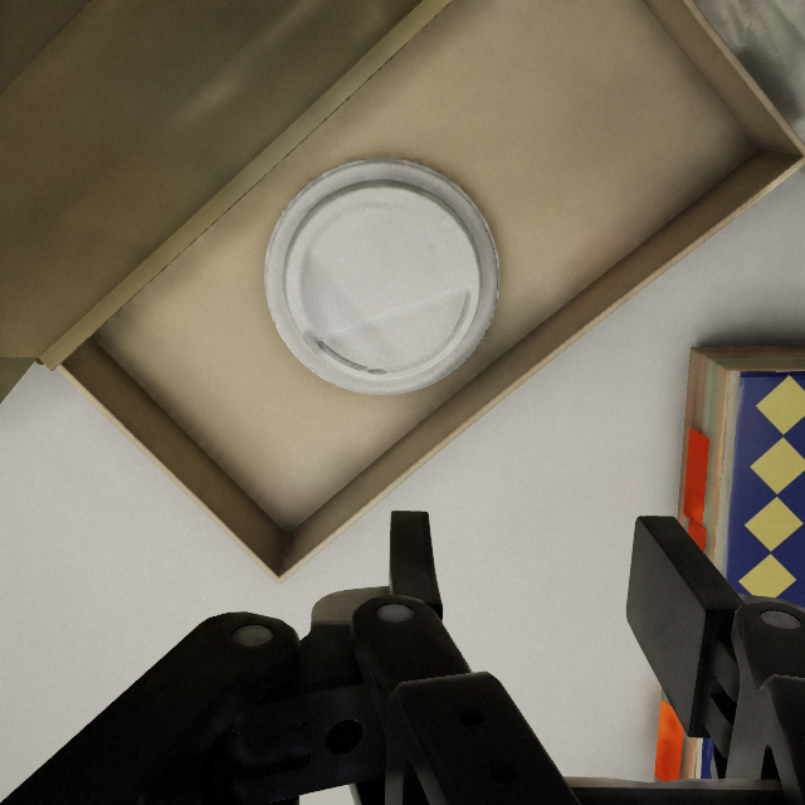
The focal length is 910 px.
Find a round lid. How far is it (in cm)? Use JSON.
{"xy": [370, 299], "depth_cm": 34.3}
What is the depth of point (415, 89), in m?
0.341
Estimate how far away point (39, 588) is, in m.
0.400
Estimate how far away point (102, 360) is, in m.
0.358
